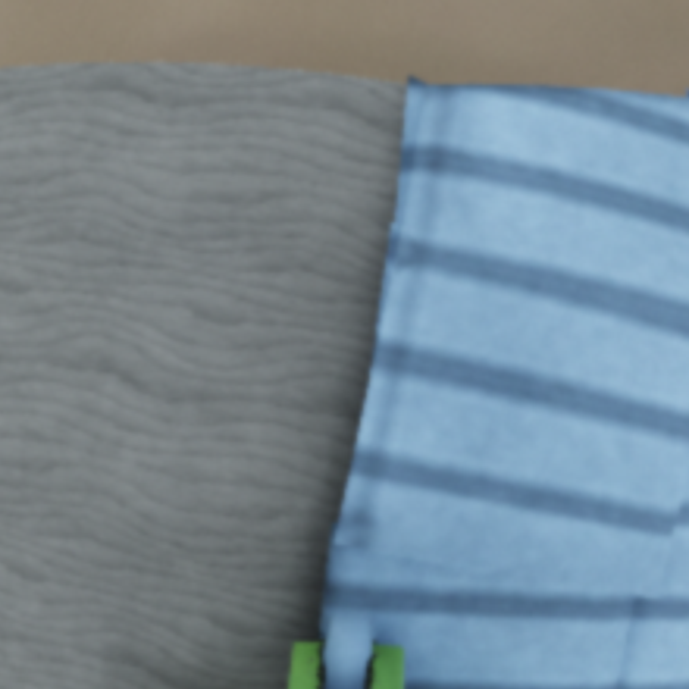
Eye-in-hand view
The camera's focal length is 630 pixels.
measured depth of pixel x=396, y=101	16.4 cm
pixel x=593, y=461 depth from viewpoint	14.5 cm
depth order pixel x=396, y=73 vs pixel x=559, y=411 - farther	pixel x=396, y=73
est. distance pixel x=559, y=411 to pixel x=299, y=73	11.3 cm
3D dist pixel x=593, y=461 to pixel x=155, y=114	14.9 cm
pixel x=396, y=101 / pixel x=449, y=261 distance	4.9 cm
